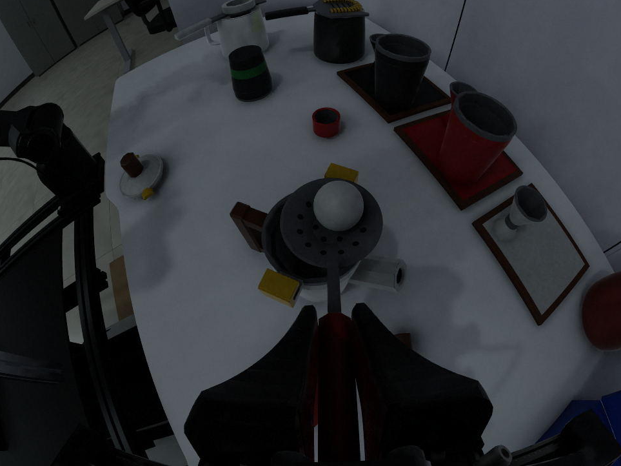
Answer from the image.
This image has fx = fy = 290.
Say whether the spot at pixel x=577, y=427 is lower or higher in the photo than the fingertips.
lower

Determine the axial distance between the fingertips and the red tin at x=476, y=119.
20.4 centimetres

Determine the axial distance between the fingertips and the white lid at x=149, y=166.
22.8 centimetres

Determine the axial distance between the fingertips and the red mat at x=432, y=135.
26.7 centimetres

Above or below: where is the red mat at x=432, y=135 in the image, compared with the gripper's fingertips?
above

